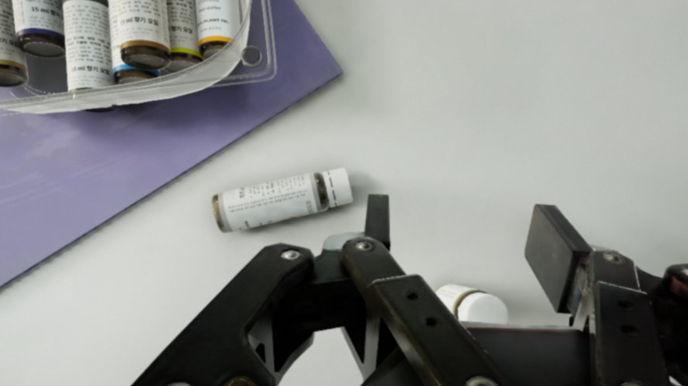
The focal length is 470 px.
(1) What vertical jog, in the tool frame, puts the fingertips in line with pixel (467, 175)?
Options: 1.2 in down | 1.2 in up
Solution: 1.2 in down
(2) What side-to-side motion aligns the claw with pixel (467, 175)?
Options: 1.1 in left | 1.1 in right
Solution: 1.1 in right
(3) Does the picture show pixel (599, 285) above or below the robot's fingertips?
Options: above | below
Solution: below
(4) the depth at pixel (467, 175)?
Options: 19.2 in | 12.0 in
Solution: 12.0 in
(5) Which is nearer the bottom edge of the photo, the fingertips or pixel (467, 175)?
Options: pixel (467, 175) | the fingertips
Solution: the fingertips
